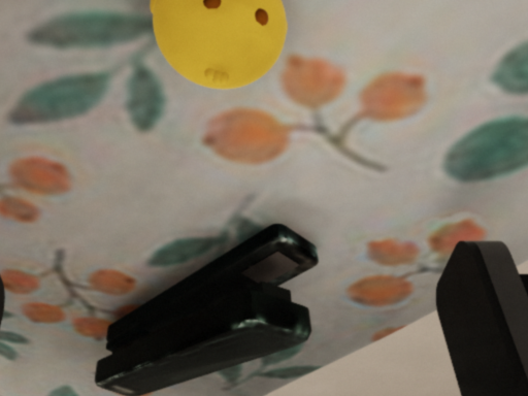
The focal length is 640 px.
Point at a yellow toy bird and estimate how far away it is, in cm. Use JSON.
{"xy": [211, 37], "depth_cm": 15.6}
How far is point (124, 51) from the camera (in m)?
0.201
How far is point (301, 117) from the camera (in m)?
0.220
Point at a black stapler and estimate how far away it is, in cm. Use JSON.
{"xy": [156, 342], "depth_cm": 27.7}
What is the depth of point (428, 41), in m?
0.197
